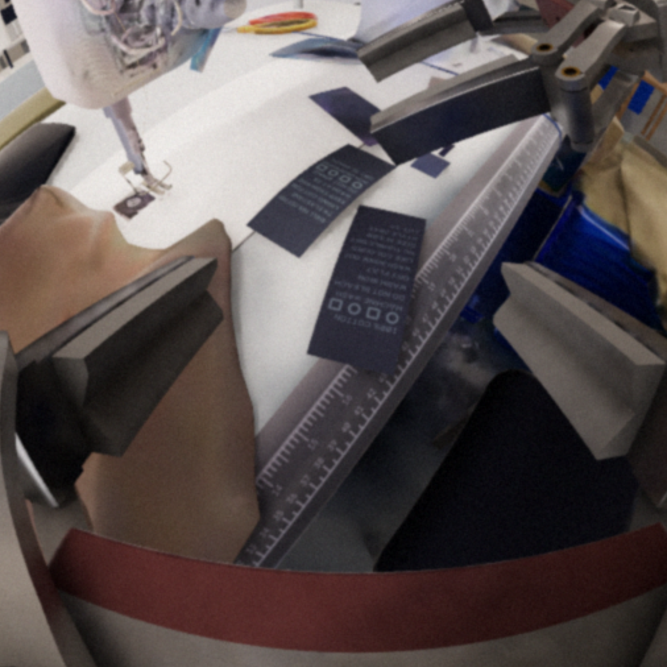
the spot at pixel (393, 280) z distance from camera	175 millimetres
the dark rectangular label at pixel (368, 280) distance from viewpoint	175 millimetres
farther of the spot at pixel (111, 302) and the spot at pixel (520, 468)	The spot at pixel (520, 468)
